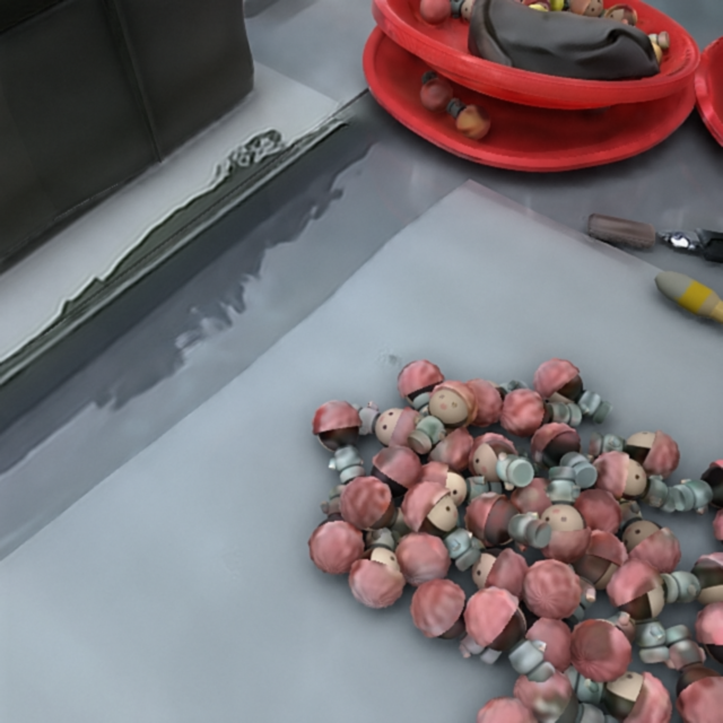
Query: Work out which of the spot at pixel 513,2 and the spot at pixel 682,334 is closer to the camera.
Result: the spot at pixel 682,334
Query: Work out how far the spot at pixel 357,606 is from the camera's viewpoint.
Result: 259 mm
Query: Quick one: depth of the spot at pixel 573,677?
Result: 237 mm
